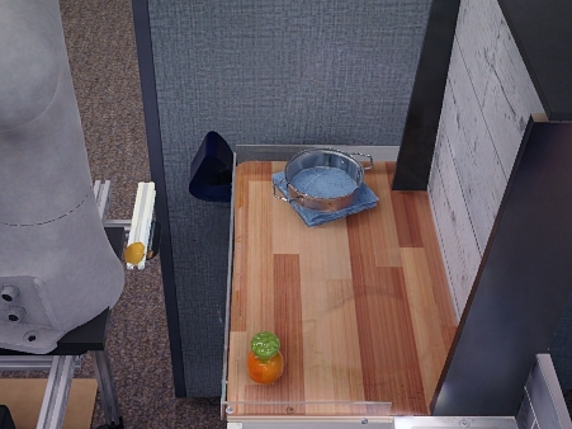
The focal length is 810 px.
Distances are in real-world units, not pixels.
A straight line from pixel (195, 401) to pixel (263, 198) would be 54.5 centimetres long.
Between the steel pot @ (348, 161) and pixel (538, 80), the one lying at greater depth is the steel pot @ (348, 161).
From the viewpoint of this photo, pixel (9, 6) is 56.8 centimetres away.
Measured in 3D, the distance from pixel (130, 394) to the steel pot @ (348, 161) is 65.8 centimetres.
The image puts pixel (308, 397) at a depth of 80.7 centimetres.
